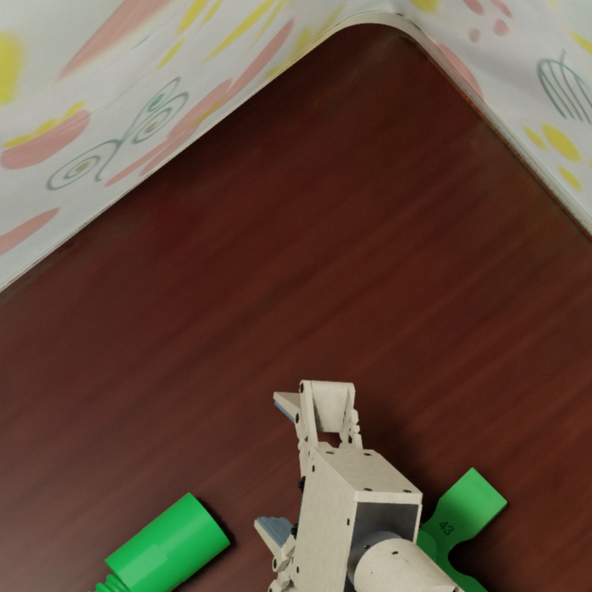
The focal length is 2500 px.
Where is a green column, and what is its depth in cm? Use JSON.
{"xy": [157, 570], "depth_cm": 154.6}
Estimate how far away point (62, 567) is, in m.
1.582
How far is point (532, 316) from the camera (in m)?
1.647
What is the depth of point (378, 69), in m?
1.685
